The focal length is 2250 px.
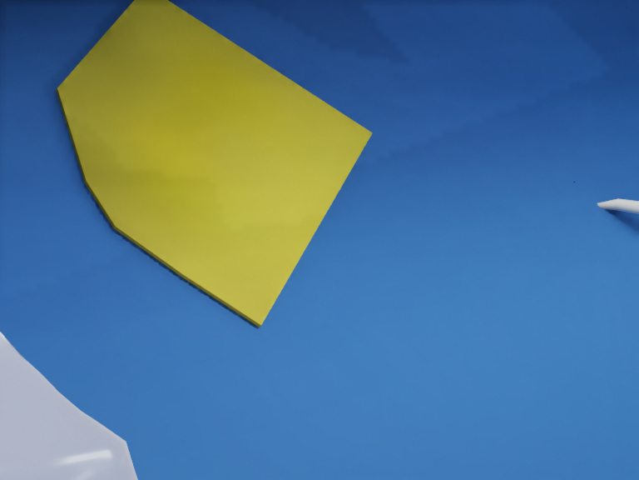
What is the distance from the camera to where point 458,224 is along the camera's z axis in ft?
1.905

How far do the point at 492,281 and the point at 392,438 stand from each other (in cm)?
8.0

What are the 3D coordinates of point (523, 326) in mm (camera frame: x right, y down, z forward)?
(51, 22, 563)

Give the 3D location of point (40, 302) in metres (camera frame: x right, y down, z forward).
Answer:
(-0.059, 0.013, 0.475)

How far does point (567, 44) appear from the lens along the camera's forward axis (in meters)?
0.685

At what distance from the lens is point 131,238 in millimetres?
504

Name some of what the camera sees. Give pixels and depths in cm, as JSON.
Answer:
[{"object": "yellow card", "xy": [163, 150], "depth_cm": 53.5}]

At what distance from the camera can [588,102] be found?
2.182ft

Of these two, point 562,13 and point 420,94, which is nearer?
point 420,94

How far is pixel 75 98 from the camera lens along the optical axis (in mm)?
531

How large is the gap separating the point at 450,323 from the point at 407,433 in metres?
0.047

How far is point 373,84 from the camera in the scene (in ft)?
1.998

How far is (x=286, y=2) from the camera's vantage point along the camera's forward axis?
0.616 m

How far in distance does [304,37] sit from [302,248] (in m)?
0.092

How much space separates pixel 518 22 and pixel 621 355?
14.0 cm

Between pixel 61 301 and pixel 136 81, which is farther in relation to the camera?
pixel 136 81

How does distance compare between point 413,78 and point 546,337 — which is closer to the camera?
point 546,337

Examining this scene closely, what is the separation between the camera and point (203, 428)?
473 millimetres
